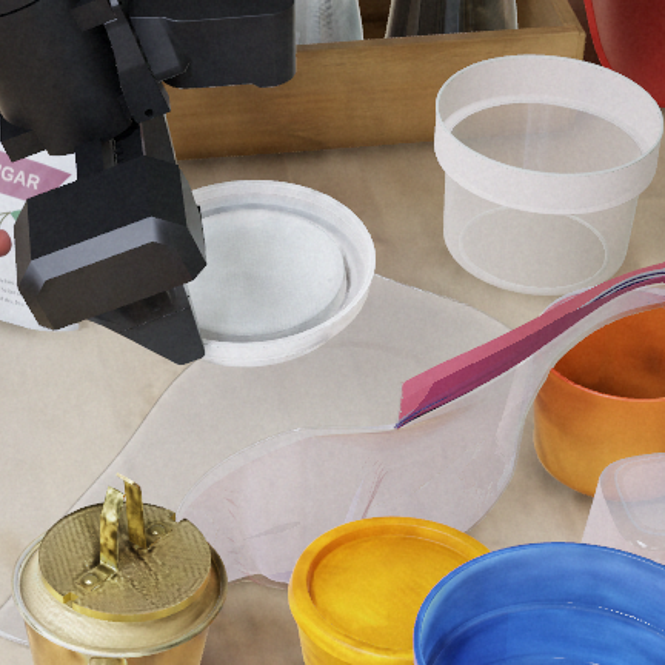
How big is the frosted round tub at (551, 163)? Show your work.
Real size ≈ 8.5 cm
Edges: (445, 175), (654, 175)
Size in pixels = 654 − 445 = 209 px
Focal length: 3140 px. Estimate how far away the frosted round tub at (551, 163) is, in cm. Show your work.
Distance = focal length × real size ÷ size in pixels = 3140 × 8.5 ÷ 209 = 127.7 cm
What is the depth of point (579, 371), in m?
1.233
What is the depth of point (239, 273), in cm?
117.0
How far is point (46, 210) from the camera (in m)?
1.065
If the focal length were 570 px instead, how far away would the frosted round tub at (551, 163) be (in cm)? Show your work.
Distance = focal length × real size ÷ size in pixels = 570 × 8.5 ÷ 209 = 23.2 cm
